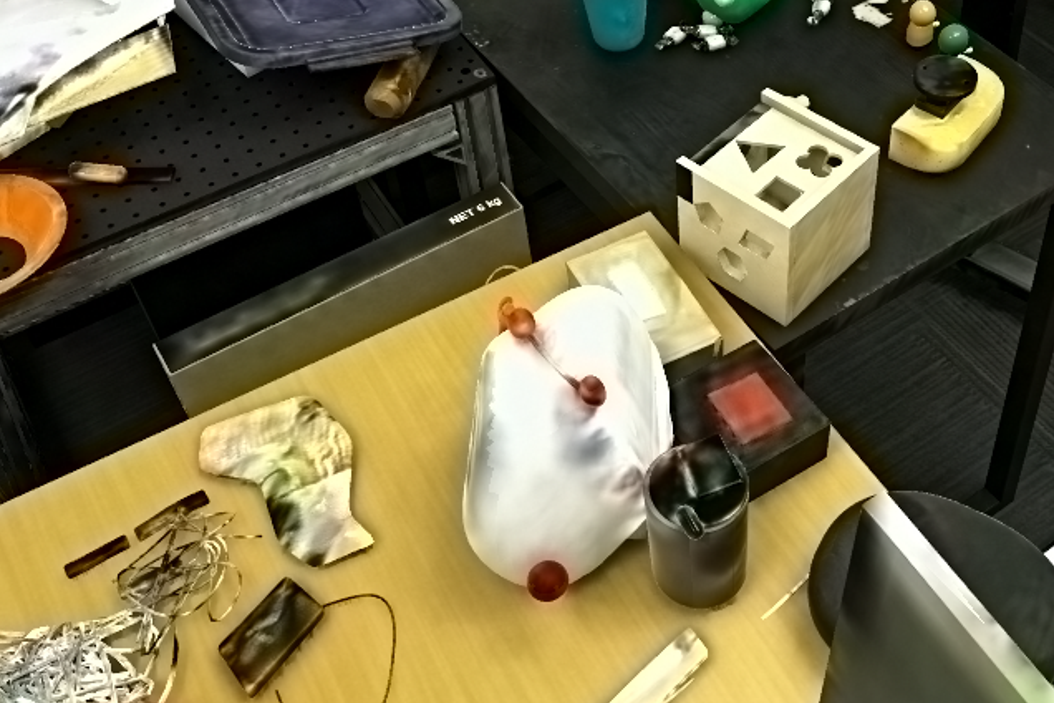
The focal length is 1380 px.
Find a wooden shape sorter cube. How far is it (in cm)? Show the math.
Location: (741, 208)
Edges: (719, 135), (846, 269)
Size in the image = sqrt((846 - 719)^2 + (269 - 135)^2) = 185 px
Real size: about 19.0 cm
Depth = focal length * real size / size in the image = 1380 * 19.0 / 185 = 141.7 cm
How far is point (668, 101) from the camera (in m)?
1.588
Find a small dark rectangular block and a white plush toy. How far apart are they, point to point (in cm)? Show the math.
Small dark rectangular block: at (254, 649), depth: about 110.3 cm
White plush toy: at (547, 387), depth: about 104.2 cm
Difference in the image plane: about 32.3 cm
Depth difference = 110.3 - 104.2 = 6.1 cm
Straight-line distance = sqrt(difference in the image plane^2 + depth difference^2) = sqrt(32.3^2 + 6.1^2) = 32.9 cm
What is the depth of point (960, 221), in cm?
145.1
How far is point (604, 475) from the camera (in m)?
1.064
